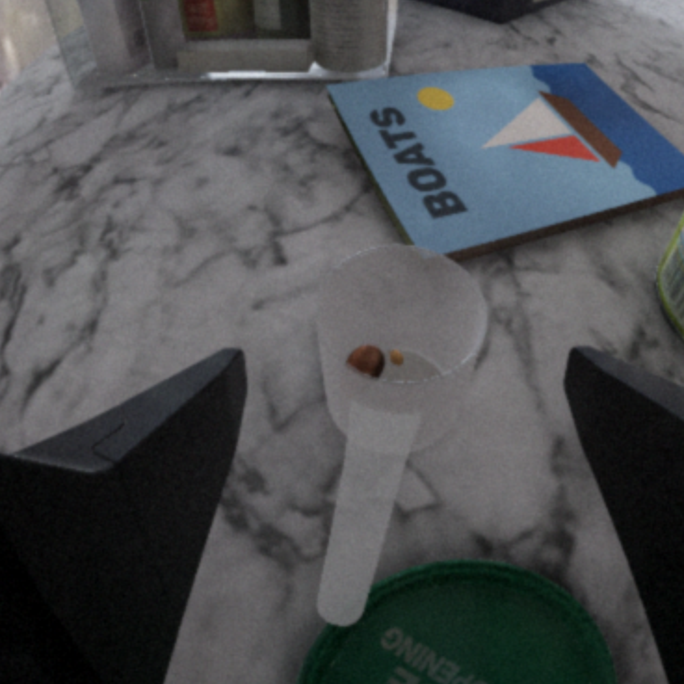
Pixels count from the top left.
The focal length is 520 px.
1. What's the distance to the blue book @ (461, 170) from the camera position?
In this image, the depth of the blue book @ (461, 170) is roughly 0.233 meters.
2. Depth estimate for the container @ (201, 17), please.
The container @ (201, 17) sits 0.277 meters from the camera.
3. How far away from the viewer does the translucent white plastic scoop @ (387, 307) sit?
The distance from the camera to the translucent white plastic scoop @ (387, 307) is 0.171 meters.
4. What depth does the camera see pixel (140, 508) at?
The estimated depth of pixel (140, 508) from the camera is 0.065 meters.
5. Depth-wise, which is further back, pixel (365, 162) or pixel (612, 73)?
Of the pair pixel (365, 162) and pixel (612, 73), the one farther out is pixel (612, 73).
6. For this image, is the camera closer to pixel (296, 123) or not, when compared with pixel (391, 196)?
no
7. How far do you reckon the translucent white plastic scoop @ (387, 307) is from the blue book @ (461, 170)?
As the crow flies, the translucent white plastic scoop @ (387, 307) to the blue book @ (461, 170) is 0.103 meters.
